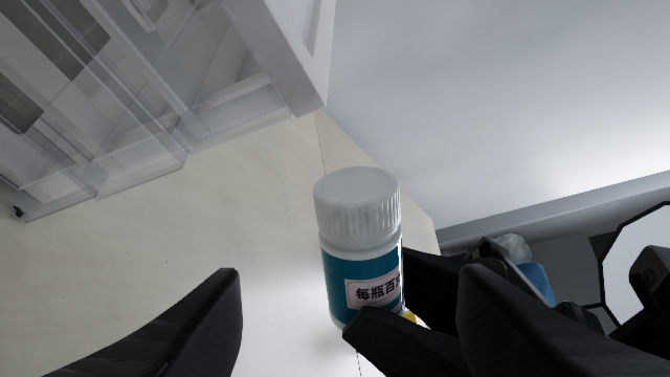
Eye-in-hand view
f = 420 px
### If the gripper were to line up with pixel (21,240), would it shift left or right? Return JSON.
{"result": "left"}

### Which is closest to the gripper fingers — pixel (329,49) or pixel (266,9)? Return JSON.
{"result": "pixel (266,9)"}

### Is pixel (21,240) beyond where the jaws end up after a 30 cm advance along their pointing direction? Return JSON.
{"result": false}

